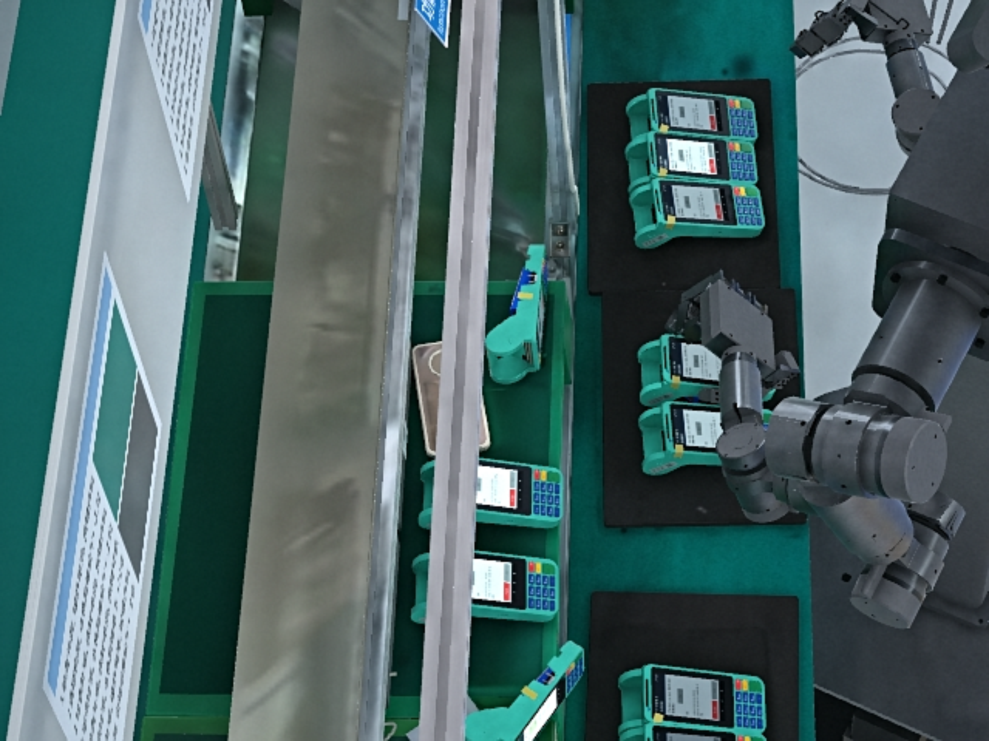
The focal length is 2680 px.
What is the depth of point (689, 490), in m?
3.368
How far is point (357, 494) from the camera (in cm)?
317.5
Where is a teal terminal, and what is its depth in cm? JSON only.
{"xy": [533, 499], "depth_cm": 322.6}
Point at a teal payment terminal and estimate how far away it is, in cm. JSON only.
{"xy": [699, 426], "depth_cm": 336.2}
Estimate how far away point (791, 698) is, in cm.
320.7
